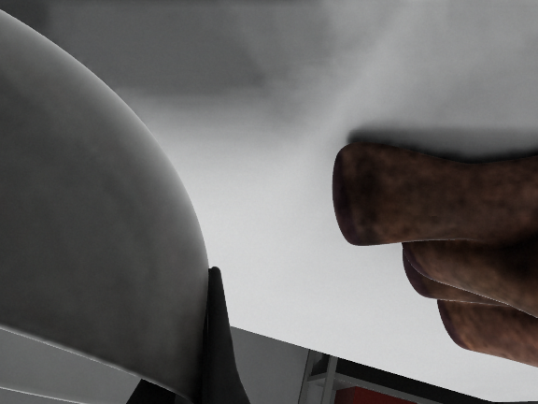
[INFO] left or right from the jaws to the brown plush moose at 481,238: right
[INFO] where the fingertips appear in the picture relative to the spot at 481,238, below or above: below
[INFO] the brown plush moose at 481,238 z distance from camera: 17.4 centimetres
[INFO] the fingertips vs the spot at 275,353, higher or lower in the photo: higher
